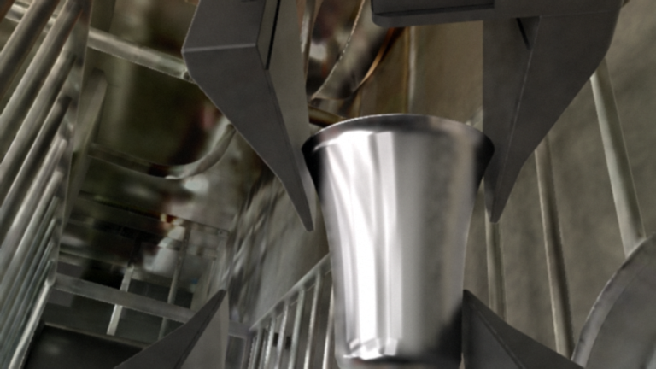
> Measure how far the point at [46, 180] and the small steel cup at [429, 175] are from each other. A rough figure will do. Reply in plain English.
Approximately 70 centimetres.
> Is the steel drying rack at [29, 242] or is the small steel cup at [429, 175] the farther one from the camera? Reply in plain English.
The steel drying rack, I'd say.
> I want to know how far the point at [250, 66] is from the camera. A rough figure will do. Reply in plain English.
Its depth is about 15 centimetres.
